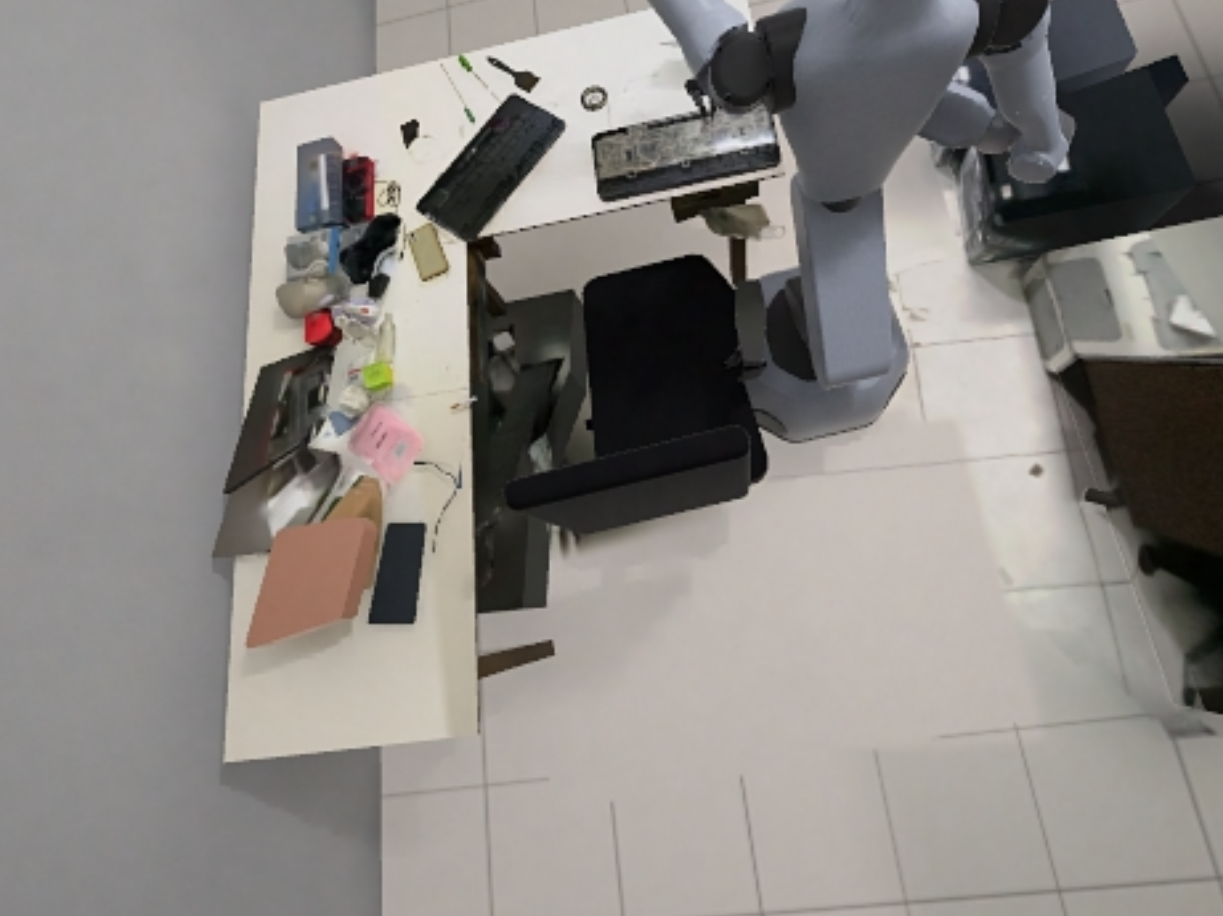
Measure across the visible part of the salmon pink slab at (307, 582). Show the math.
Actual span ~ 21.1 cm
Opposite edges: (265, 572), (360, 596)
Apparent span = sqrt((360 - 265)**2 + (596 - 572)**2) = 98 px
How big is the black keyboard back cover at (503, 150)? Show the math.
Actual span ~ 42.1 cm
Opposite edges: (440, 227), (540, 106)
Apparent span = sqrt((540 - 440)**2 + (227 - 106)**2) = 157 px
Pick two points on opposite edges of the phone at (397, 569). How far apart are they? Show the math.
Actual span ~ 21.7 cm
Opposite edges: (391, 623), (404, 523)
Apparent span = sqrt((404 - 391)**2 + (623 - 523)**2) = 101 px
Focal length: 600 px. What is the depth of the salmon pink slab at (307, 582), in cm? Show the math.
Depth = focal length * actual span / apparent span = 600 * 21.1 / 98 = 129.2 cm
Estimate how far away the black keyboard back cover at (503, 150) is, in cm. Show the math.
Depth = focal length * actual span / apparent span = 600 * 42.1 / 157 = 160.9 cm
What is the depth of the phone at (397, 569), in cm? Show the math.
Depth = focal length * actual span / apparent span = 600 * 21.7 / 101 = 128.9 cm
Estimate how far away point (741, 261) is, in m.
2.019
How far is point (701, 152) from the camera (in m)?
1.460
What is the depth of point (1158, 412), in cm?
174.4
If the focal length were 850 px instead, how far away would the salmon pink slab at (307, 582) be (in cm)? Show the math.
Depth = focal length * actual span / apparent span = 850 * 21.1 / 98 = 183.0 cm
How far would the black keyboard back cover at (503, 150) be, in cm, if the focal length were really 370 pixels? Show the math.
Depth = focal length * actual span / apparent span = 370 * 42.1 / 157 = 99.2 cm
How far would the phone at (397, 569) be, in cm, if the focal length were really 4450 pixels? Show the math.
Depth = focal length * actual span / apparent span = 4450 * 21.7 / 101 = 956.1 cm
